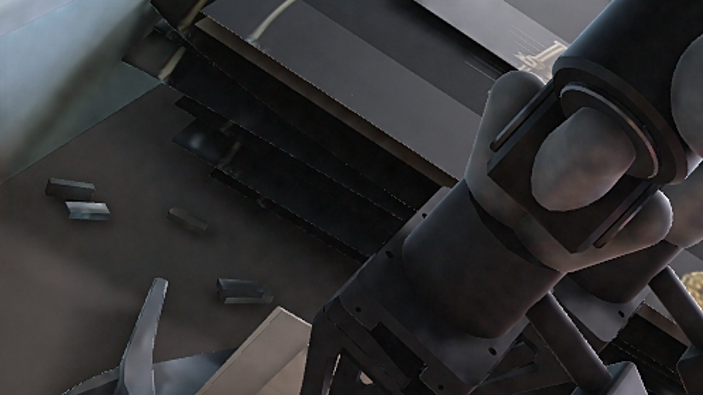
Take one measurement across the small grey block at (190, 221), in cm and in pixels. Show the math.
Actual size ≈ 2.3 cm
Edges: (169, 211), (205, 229)
Size in the image = √((205 - 169)² + (229 - 211)²) = 40 px
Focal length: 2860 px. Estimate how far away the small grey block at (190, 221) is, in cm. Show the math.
Depth = focal length · actual size / size in the image = 2860 · 2.3 / 40 = 164.4 cm
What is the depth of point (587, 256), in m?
1.112
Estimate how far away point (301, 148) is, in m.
1.593
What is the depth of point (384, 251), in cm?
115.2
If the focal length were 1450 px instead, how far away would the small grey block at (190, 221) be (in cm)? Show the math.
Depth = focal length · actual size / size in the image = 1450 · 2.3 / 40 = 83.4 cm
